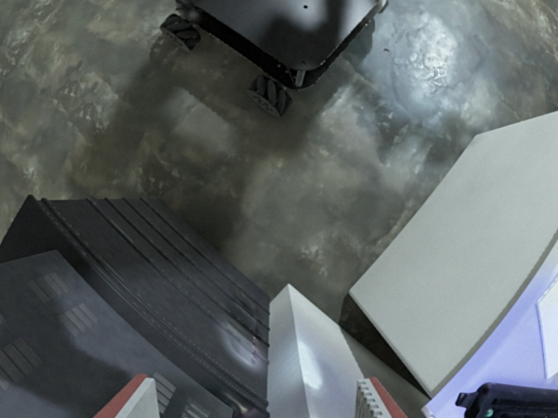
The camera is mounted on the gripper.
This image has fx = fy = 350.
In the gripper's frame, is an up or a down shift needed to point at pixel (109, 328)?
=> Down
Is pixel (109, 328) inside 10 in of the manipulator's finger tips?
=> No
